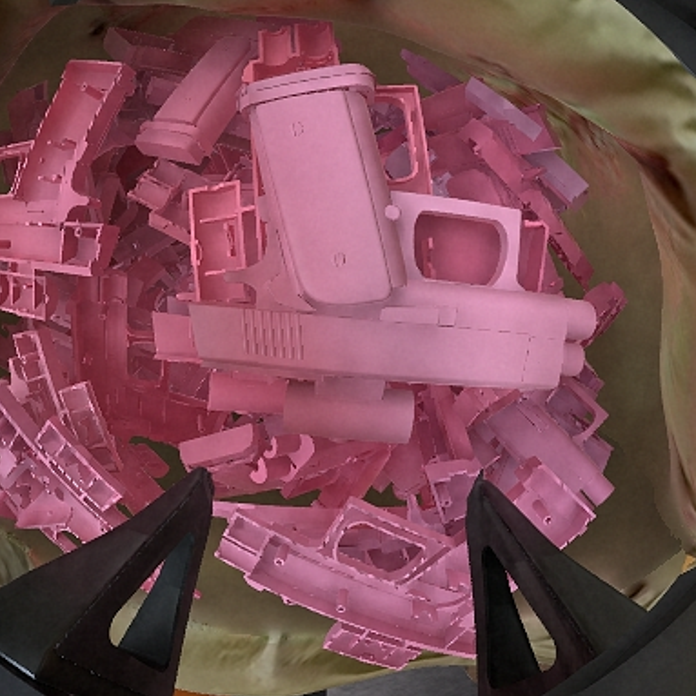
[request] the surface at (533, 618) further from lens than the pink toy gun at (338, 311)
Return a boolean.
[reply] True
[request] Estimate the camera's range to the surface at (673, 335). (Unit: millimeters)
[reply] Around 91 mm.
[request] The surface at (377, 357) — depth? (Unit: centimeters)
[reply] 11.5 cm.
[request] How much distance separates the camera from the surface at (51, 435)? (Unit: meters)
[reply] I'd say 0.122 m.
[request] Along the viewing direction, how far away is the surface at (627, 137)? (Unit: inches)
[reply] It's 2.7 in away.
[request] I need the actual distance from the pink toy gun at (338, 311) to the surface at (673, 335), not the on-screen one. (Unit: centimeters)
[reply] That's roughly 11.8 cm.
